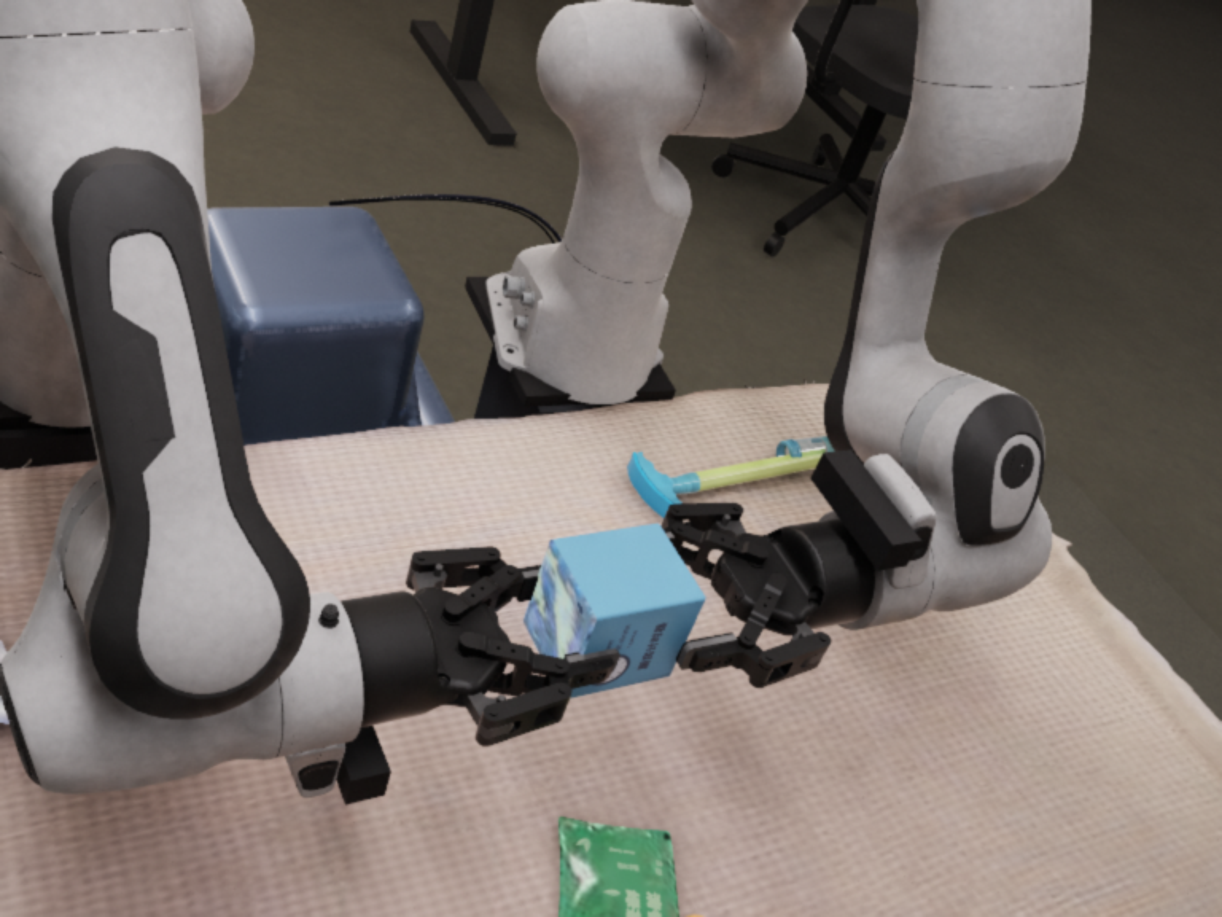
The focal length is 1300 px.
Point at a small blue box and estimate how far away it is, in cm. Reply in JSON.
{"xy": [657, 593], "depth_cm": 81.5}
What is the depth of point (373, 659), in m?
0.73
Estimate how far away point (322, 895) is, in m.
0.86
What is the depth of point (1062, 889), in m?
1.03
